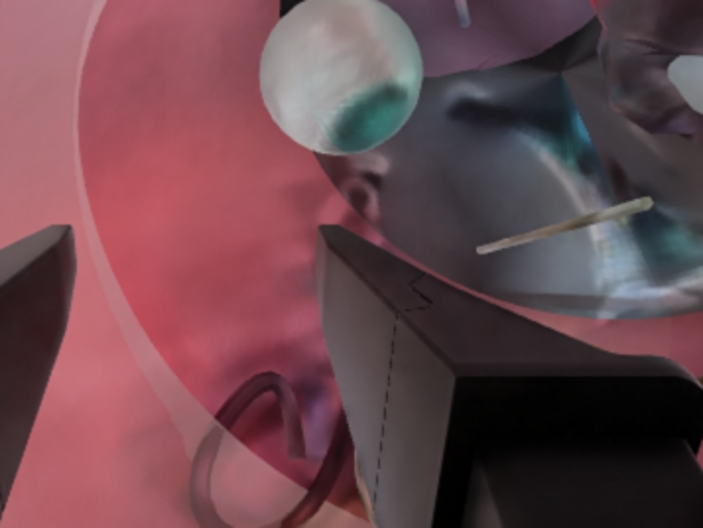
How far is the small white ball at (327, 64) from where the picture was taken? 0.215 m
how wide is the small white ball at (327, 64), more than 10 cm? no
